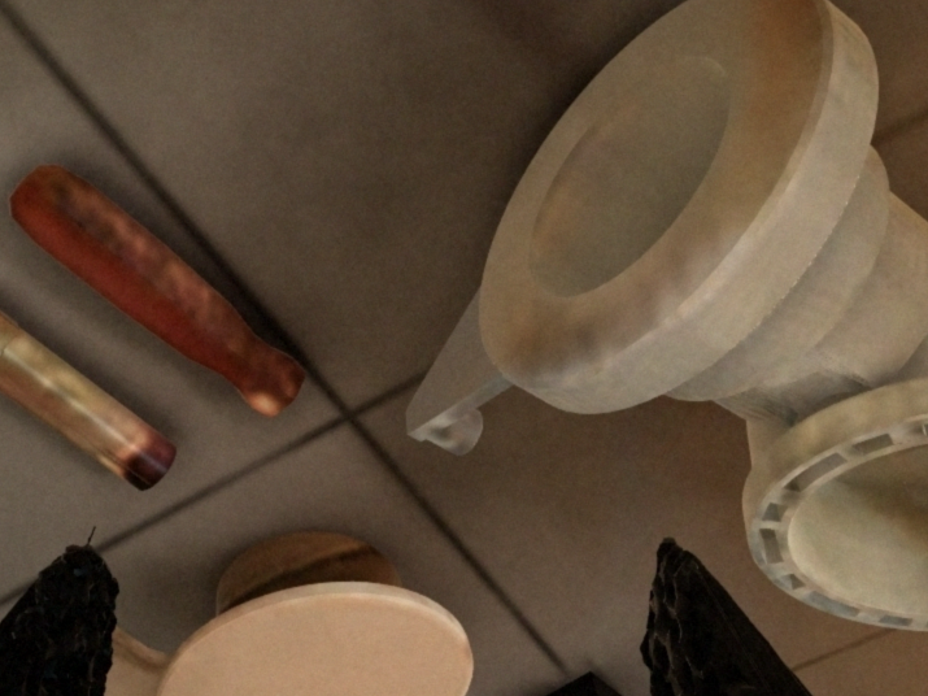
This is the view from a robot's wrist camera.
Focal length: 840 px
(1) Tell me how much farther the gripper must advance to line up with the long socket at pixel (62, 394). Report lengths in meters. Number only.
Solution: 0.084
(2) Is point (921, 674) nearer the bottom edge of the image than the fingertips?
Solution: yes
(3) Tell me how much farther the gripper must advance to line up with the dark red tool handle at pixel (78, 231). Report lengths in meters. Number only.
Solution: 0.088
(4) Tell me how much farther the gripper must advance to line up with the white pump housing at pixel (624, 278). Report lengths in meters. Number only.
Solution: 0.043
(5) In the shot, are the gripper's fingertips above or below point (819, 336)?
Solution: below
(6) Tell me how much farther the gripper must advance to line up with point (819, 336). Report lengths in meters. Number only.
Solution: 0.038
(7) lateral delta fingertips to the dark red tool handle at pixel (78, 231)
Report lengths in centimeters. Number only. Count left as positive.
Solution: +6.7
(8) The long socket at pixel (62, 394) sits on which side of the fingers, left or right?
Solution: left
